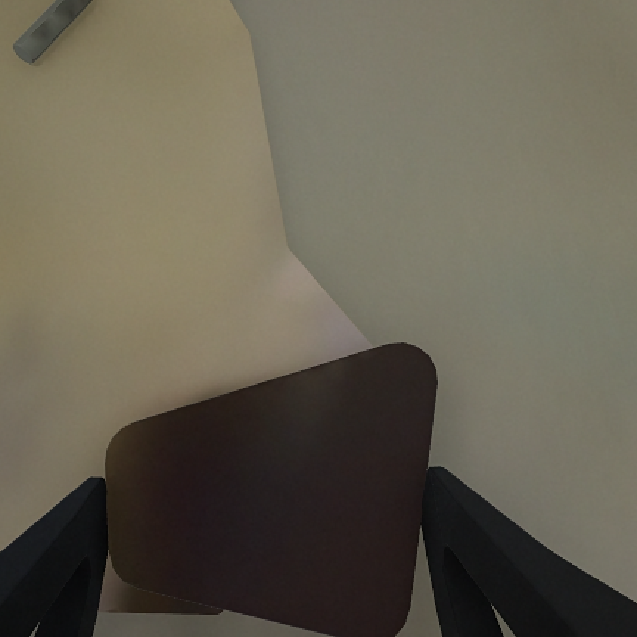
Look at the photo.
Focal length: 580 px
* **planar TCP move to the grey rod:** left by 7.5 centimeters and up by 7.6 centimeters
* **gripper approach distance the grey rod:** 12.6 centimeters
